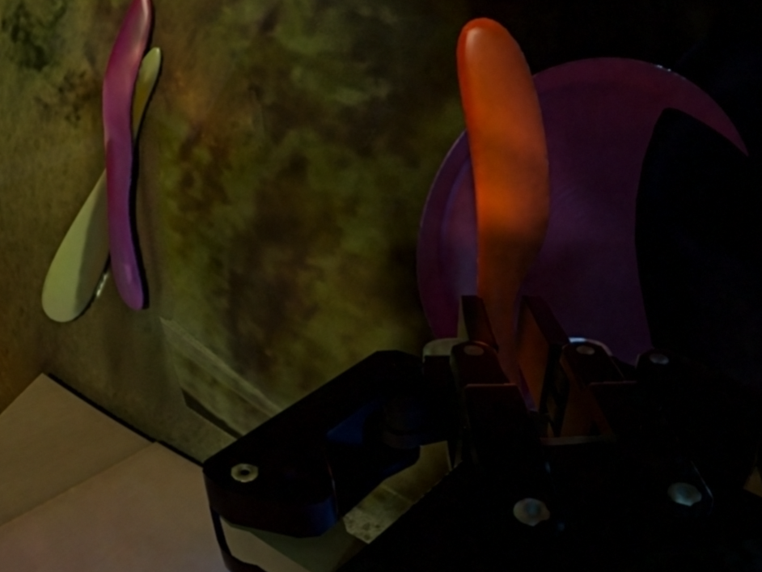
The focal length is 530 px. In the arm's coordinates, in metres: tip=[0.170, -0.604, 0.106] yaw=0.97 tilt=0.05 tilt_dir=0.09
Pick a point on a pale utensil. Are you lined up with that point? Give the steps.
Pale utensil: pixel (65, 272)
Spot straight below the gripper: (460, 237)
Gap right in the picture ≈ -0.221 m
Gap up in the picture ≈ -0.023 m
Picture right, in the arm's axes = (cos(yaw), sin(yaw)) = (cos(0.97), sin(0.97)) = (0.565, 0.825)
Picture up, in the arm's axes = (-sin(yaw), cos(yaw)) = (-0.825, 0.565)
Move = gap right * picture right + gap up * picture up = -0.221 * (0.565, 0.825) + (-0.023) * (-0.825, 0.565) = (-0.106, -0.195) m
Goal = tip + move = (0.170, -0.604) + (-0.106, -0.195) = (0.064, -0.799) m
Distance to move = sqrt((-0.106)^2 + (-0.195)^2) = 0.222 m
Lined up (within 0.02 m)? 0.222 >= 0.02, so no
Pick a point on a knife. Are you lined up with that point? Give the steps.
Knife: pixel (114, 100)
Spot straight below the gripper: (460, 237)
Gap right in the picture ≈ -0.173 m
Gap up in the picture ≈ 0.070 m
Picture right, in the arm's axes = (cos(yaw), sin(yaw)) = (cos(0.97), sin(0.97)) = (0.565, 0.825)
Picture up, in the arm's axes = (-sin(yaw), cos(yaw)) = (-0.825, 0.565)
Move = gap right * picture right + gap up * picture up = -0.173 * (0.565, 0.825) + 0.070 * (-0.825, 0.565) = (-0.155, -0.103) m
Goal = tip + move = (0.170, -0.604) + (-0.155, -0.103) = (0.015, -0.707) m
Distance to move = sqrt((-0.155)^2 + (-0.103)^2) = 0.186 m
Lined up (within 0.02 m)? 0.186 >= 0.02, so no
